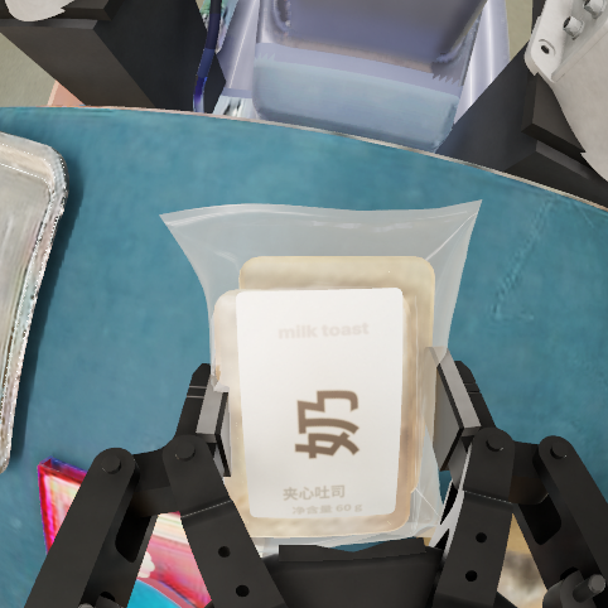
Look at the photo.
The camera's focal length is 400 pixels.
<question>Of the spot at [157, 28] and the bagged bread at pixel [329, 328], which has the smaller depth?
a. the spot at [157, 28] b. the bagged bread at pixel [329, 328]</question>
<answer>b. the bagged bread at pixel [329, 328]</answer>
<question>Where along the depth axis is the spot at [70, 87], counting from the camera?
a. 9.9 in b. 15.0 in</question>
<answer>b. 15.0 in</answer>
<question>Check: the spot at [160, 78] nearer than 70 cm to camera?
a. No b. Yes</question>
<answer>b. Yes</answer>
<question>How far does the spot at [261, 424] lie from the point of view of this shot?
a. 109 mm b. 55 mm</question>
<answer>a. 109 mm</answer>
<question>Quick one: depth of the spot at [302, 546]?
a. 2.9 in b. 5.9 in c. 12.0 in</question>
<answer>a. 2.9 in</answer>
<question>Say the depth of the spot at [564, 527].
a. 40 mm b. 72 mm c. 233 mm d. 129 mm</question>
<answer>b. 72 mm</answer>
